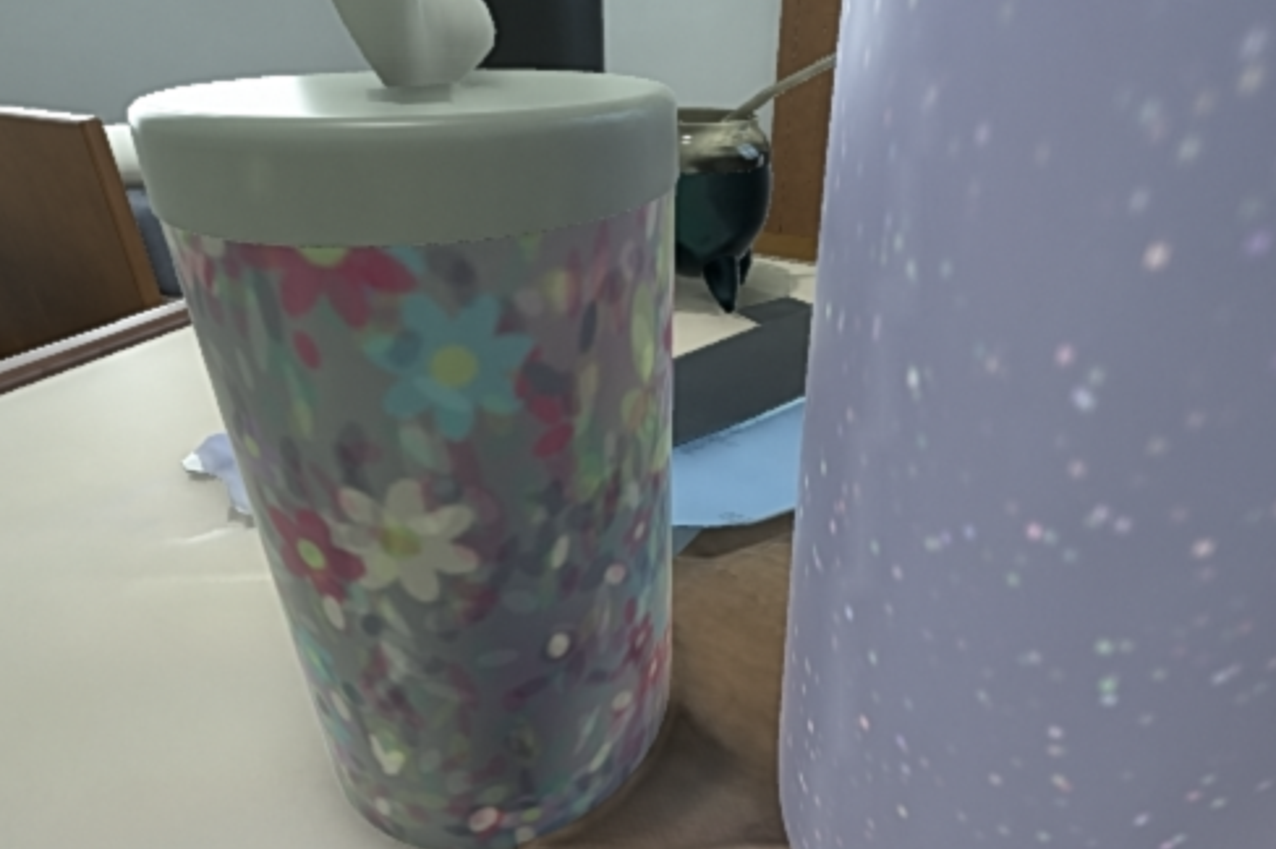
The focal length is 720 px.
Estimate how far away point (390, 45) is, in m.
0.12
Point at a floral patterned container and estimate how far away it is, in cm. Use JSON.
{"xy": [471, 385], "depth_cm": 11.3}
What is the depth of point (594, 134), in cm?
10.7
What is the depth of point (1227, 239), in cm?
6.1
